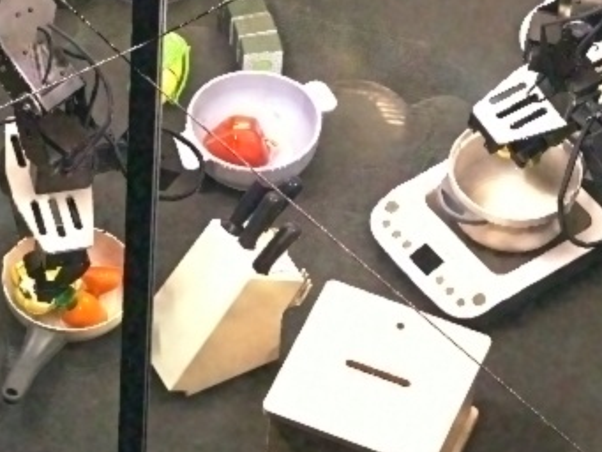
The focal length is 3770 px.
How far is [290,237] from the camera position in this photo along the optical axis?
3.121 metres

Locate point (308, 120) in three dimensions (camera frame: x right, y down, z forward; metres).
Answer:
(0.006, -0.094, 3.385)

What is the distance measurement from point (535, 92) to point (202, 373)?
1.213 feet

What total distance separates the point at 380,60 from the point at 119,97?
24.6cm

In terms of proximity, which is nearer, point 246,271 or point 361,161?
point 246,271

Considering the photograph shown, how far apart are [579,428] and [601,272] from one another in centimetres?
17.2

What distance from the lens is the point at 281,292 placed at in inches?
124.91

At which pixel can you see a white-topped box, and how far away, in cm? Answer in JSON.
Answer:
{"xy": [392, 396], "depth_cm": 309.7}

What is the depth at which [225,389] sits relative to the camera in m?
3.229

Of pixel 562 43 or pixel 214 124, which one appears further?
pixel 214 124

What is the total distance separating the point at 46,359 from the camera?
10.507ft

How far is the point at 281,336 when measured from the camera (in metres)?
3.268

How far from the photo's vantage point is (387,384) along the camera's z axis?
3.104m

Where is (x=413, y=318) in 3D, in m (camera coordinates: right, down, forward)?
(0.094, 0.077, 3.148)

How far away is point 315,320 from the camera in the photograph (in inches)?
123.68

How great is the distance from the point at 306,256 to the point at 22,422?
307 millimetres

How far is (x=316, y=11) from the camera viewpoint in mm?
3508

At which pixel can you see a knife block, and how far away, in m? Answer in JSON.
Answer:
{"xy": [198, 322], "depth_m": 3.174}

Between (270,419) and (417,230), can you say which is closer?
(270,419)
